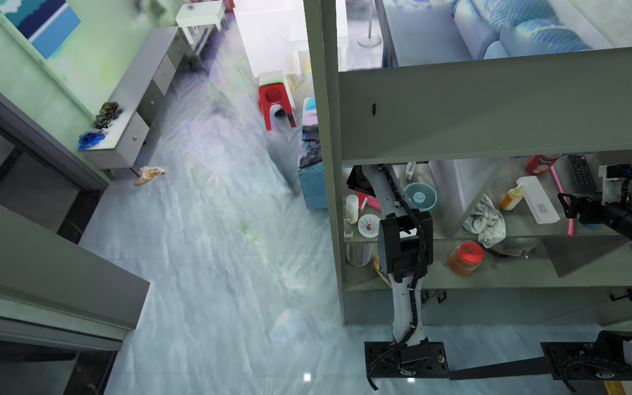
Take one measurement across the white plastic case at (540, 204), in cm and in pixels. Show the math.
True span ≈ 15.3 cm
Endpoints: (526, 176), (549, 223)
Span in the image = √((549 - 526)² + (223 - 176)²) = 52 px
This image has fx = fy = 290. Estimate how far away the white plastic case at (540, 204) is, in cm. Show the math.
Distance from the camera = focal length · true span / span in the image = 290 · 15.3 / 52 = 85.3 cm
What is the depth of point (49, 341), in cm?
159.1
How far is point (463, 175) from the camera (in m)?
0.715
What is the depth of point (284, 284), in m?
2.128
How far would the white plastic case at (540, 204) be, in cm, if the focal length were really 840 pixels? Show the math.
Distance from the camera = focal length · true span / span in the image = 840 · 15.3 / 52 = 247.2 cm
